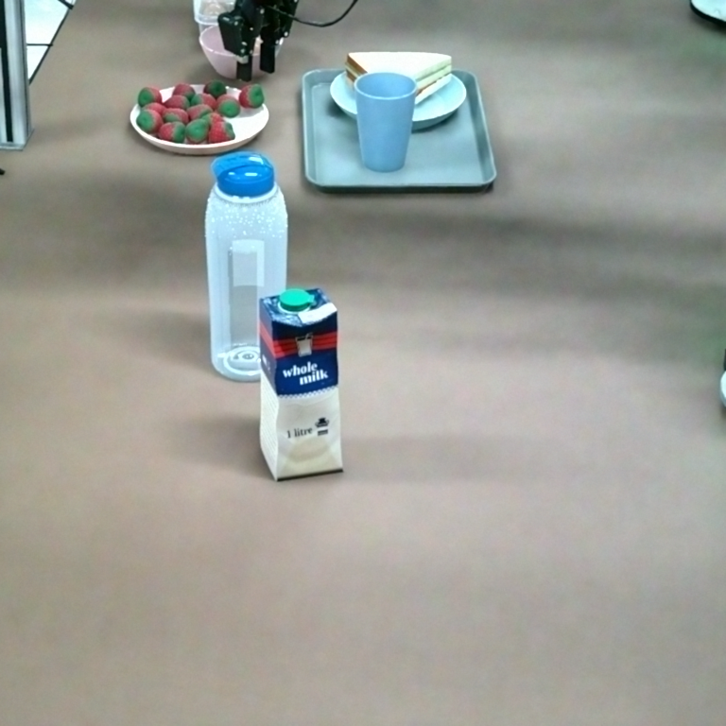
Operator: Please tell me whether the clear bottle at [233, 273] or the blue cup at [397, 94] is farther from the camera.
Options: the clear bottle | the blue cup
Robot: the blue cup
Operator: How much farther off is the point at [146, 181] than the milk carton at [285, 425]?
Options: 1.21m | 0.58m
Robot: 0.58m
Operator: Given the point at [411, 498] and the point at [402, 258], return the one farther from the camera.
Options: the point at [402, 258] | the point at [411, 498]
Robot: the point at [402, 258]
